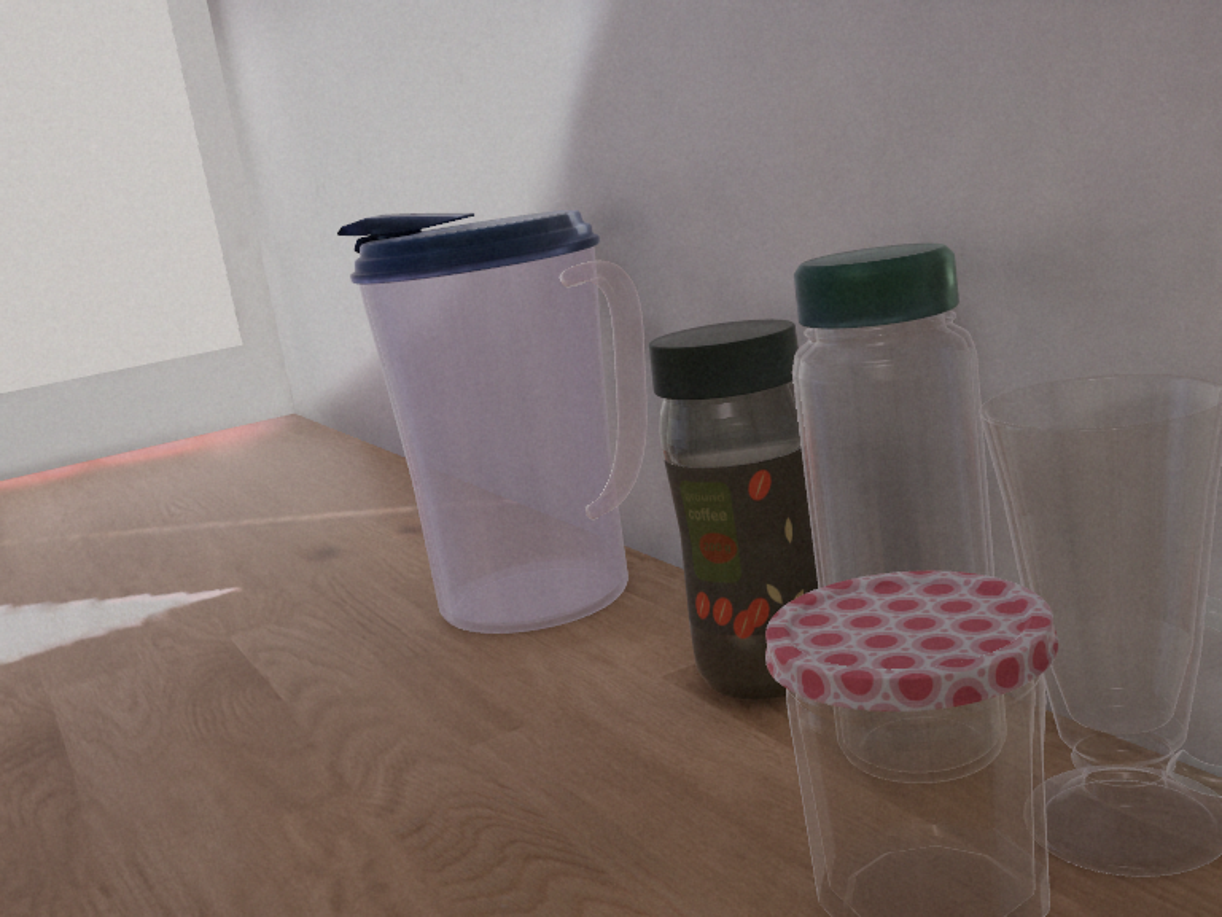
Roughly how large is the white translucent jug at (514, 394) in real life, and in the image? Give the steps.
Real size ~ 19.8 cm
Edges: (494, 267), (553, 626)
Size in the image = sqrt((553 - 494)**2 + (626 - 267)**2) = 364 px
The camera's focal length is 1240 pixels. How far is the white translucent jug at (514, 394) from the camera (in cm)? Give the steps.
Distance from the camera = focal length * real size / size in the image = 1240 * 19.8 / 364 = 67.5 cm
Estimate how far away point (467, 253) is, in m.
0.62
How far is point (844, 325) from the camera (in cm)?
43.1
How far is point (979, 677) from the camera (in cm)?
33.6
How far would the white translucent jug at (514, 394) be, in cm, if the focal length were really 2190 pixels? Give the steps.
Distance from the camera = focal length * real size / size in the image = 2190 * 19.8 / 364 = 119.1 cm
